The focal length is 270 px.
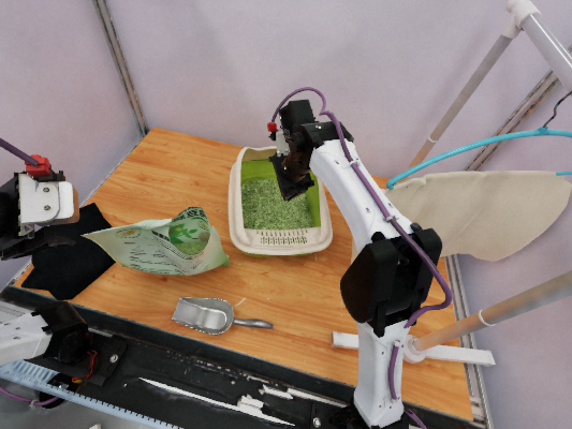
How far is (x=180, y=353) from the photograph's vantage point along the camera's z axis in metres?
0.600

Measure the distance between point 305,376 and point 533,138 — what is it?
81.8 cm

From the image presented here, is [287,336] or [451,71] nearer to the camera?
[287,336]

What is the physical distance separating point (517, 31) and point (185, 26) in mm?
788

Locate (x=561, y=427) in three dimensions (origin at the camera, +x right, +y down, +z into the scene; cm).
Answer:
(48.5, 37.7, 51.4)

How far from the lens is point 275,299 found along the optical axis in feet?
2.289

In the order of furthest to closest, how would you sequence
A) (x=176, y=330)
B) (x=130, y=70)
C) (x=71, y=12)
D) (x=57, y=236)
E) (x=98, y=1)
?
(x=130, y=70) > (x=98, y=1) > (x=71, y=12) > (x=176, y=330) > (x=57, y=236)

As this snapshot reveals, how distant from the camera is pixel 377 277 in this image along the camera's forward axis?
309 millimetres

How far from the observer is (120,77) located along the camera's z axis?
0.894 m

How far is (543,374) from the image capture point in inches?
22.31

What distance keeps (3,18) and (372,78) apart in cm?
87.9

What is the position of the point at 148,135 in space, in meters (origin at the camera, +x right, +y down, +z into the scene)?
(-0.541, -0.308, 1.030)

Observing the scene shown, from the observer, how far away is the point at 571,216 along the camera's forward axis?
0.592 metres

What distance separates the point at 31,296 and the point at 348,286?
0.760 metres

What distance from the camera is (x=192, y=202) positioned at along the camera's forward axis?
85.7 centimetres

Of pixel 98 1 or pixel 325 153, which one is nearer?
pixel 325 153

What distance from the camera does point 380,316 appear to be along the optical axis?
346mm
